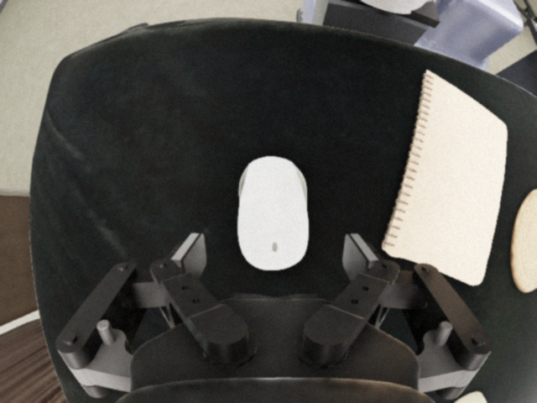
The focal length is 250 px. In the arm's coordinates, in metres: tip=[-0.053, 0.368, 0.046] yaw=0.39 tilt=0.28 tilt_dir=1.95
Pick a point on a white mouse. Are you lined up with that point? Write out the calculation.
White mouse: at (280, 227)
Where the gripper would land: (274, 236)
Error right in the picture ≈ 0.005 m
Error up in the picture ≈ 0.007 m
Picture right, in the arm's axes = (cos(yaw), sin(yaw)) = (cos(0.39), sin(0.39)) = (0.925, 0.380)
Picture up, in the arm's axes = (-sin(yaw), cos(yaw)) = (-0.380, 0.925)
Move = error right * picture right + error up * picture up = 0.005 * (0.925, 0.380) + 0.007 * (-0.380, 0.925) = (0.002, 0.008) m
New position = tip + move = (-0.053, 0.368) + (0.002, 0.008) = (-0.051, 0.376) m
Length of the move = sqrt(0.002^2 + 0.008^2) = 0.008 m
Lined up (within 0.02 m)? 0.008 < 0.02, so yes
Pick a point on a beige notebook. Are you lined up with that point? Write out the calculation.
Beige notebook: at (465, 172)
Where the gripper would land: (274, 236)
Error right in the picture ≈ 0.215 m
Error up in the picture ≈ 0.060 m
Picture right, in the arm's axes = (cos(yaw), sin(yaw)) = (cos(0.39), sin(0.39)) = (0.925, 0.380)
Picture up, in the arm's axes = (-sin(yaw), cos(yaw)) = (-0.380, 0.925)
Move = error right * picture right + error up * picture up = 0.215 * (0.925, 0.380) + 0.060 * (-0.380, 0.925) = (0.176, 0.137) m
New position = tip + move = (-0.053, 0.368) + (0.176, 0.137) = (0.123, 0.505) m
Length of the move = sqrt(0.176^2 + 0.137^2) = 0.223 m
Lined up (within 0.02 m)? 0.223 >= 0.02, so no
